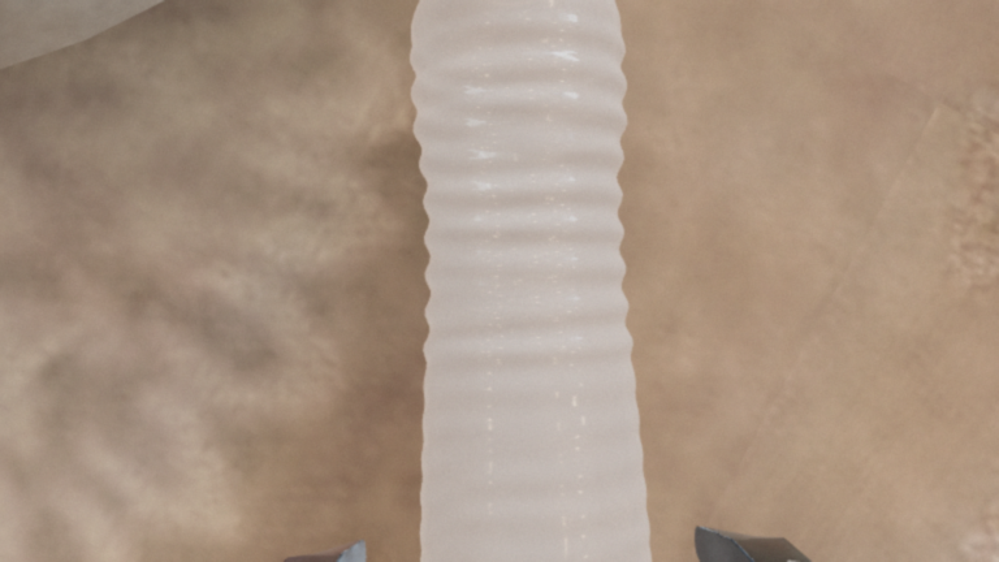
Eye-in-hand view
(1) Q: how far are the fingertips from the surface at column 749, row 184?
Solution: Around 122 millimetres, I'd say.
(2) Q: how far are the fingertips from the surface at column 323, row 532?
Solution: Around 64 millimetres, I'd say.
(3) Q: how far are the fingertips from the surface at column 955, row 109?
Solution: Around 180 millimetres, I'd say.
